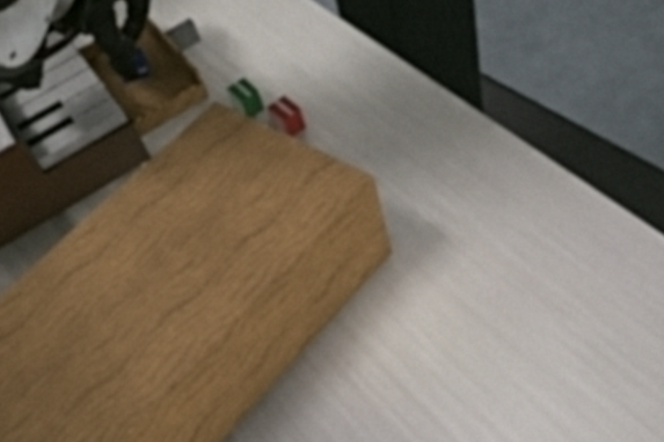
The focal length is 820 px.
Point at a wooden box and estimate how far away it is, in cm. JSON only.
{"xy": [177, 348], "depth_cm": 46.6}
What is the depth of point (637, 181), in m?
1.31
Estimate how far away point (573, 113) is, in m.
1.61
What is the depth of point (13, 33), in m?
0.50
